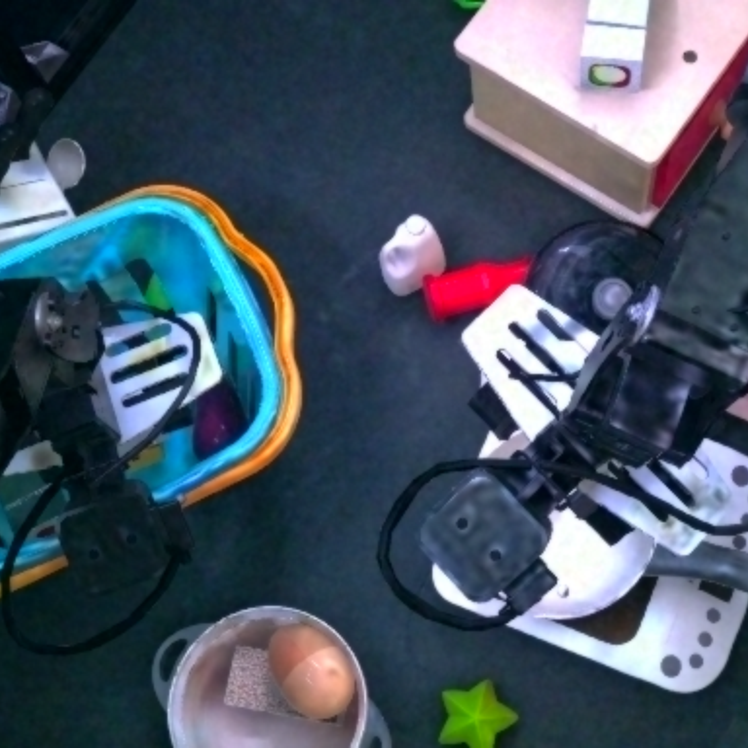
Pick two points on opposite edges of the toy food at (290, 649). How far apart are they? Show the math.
Real size: about 3.5 cm
Edge pixels: (269, 666), (317, 630)
Apparent size = sqrt((317 - 269)^2 + (666 - 630)^2) = 60 px
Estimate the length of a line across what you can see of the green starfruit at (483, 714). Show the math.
Real size: about 4.2 cm
Edge pixels: (448, 711), (517, 717)
Apparent size = sqrt((517 - 448)^2 + (717 - 711)^2) = 69 px
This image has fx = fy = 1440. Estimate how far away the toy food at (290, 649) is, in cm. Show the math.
Depth = focal length * real size / apparent size = 1440 * 3.5 / 60 = 84.0 cm
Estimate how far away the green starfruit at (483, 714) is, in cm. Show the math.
Depth = focal length * real size / apparent size = 1440 * 4.2 / 69 = 87.7 cm
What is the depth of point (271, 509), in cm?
92.5
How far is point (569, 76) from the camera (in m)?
0.884
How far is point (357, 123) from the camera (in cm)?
100.6
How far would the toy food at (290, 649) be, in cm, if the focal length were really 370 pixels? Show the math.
Depth = focal length * real size / apparent size = 370 * 3.5 / 60 = 21.6 cm
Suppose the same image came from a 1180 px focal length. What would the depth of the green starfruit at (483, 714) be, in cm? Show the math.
Depth = focal length * real size / apparent size = 1180 * 4.2 / 69 = 71.8 cm
